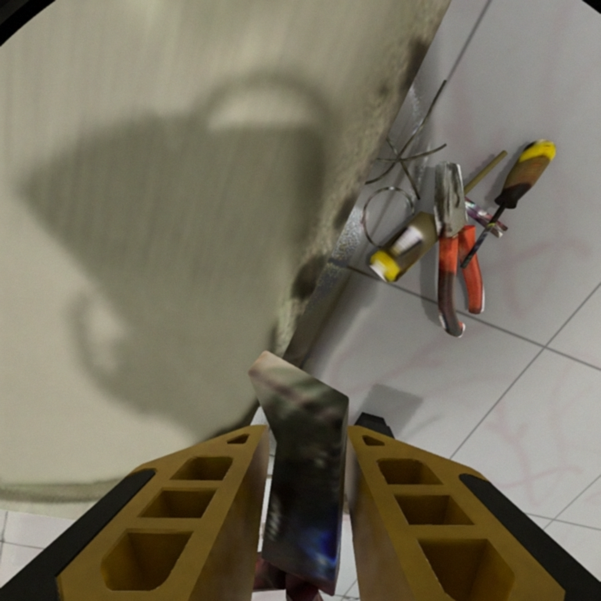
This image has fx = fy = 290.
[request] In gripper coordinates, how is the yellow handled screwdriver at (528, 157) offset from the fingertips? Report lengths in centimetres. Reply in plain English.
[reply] Roughly 22.0 cm to the right, 10.5 cm up and 25.1 cm forward.
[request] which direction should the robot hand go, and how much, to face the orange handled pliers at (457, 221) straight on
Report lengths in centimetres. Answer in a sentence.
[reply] Move the gripper 15.1 cm to the right and 4.6 cm up.
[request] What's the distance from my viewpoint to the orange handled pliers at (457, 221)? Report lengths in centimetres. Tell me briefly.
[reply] Depth: 28.8 cm.
